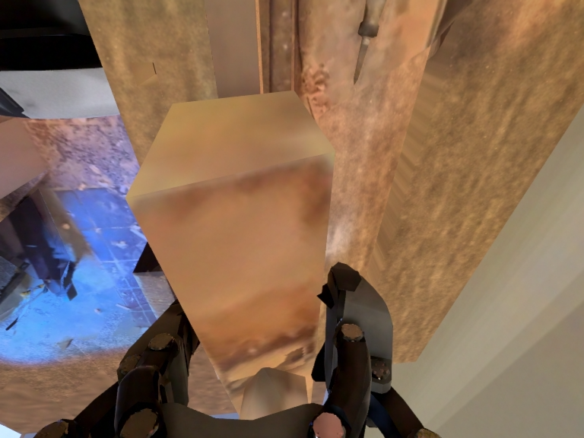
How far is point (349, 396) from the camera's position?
0.222 feet

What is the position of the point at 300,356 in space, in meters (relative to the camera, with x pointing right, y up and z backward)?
(0.005, -0.080, -0.159)

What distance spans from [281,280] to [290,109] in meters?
0.063

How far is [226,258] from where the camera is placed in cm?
8.4

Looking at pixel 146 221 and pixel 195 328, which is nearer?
pixel 146 221

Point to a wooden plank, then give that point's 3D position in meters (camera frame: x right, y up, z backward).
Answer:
[236, 74], at (-0.024, 0.062, -0.115)

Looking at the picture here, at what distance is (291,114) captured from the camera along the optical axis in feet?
0.313

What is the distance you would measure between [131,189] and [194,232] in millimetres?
18

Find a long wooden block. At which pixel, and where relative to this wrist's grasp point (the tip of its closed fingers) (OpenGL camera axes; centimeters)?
[257,180], offset (0.6, 5.3, 8.1)

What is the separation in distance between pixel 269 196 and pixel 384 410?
0.076m

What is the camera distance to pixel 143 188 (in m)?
0.064

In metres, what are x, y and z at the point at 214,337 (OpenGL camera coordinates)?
(-0.032, -0.049, -0.113)

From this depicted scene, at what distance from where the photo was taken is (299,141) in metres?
0.076

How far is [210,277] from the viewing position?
3.45 inches

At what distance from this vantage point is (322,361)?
0.137 m

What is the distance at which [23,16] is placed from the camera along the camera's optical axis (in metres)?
0.688

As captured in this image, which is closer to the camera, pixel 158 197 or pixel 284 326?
pixel 158 197

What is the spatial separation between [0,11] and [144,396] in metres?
1.042

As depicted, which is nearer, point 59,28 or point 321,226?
point 321,226
